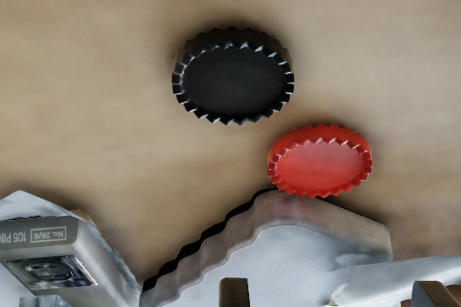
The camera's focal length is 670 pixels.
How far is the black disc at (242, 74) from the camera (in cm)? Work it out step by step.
True size: about 3.2 cm
Edges: (171, 78), (293, 72)
Apparent size = sqrt((293 - 171)^2 + (78 - 72)^2) = 122 px
Distance = focal length * true size / apparent size = 670 * 3.2 / 122 = 17.6 cm
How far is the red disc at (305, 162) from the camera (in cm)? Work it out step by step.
True size: about 3.2 cm
Edges: (267, 167), (372, 154)
Apparent size = sqrt((372 - 267)^2 + (167 - 154)^2) = 106 px
Distance = focal length * true size / apparent size = 670 * 3.2 / 106 = 20.2 cm
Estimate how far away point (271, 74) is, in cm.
17.3
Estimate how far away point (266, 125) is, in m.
0.20
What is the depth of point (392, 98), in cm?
18.8
